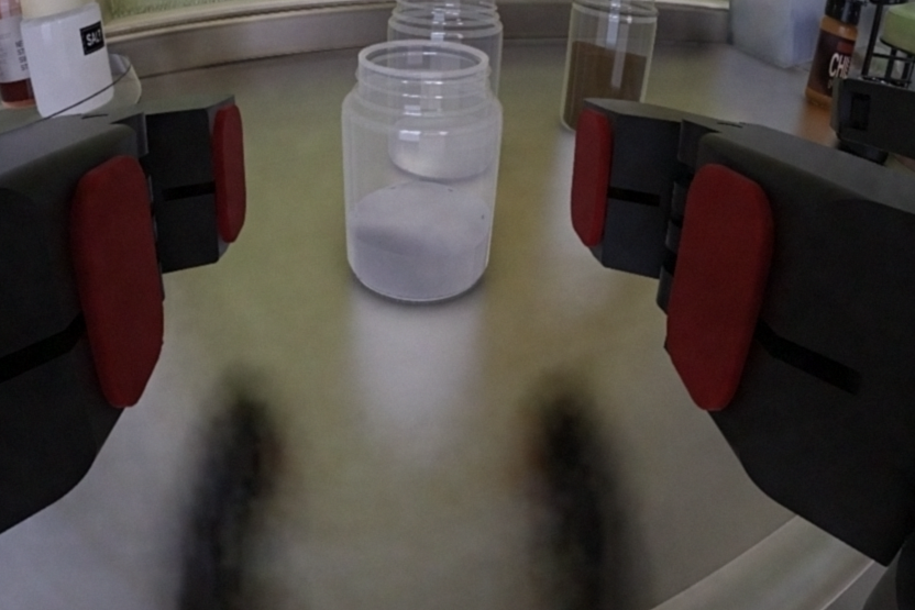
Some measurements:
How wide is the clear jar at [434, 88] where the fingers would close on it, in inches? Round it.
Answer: 2 in
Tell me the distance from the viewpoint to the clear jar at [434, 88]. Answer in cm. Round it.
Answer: 16 cm
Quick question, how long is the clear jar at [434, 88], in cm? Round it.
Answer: 9 cm
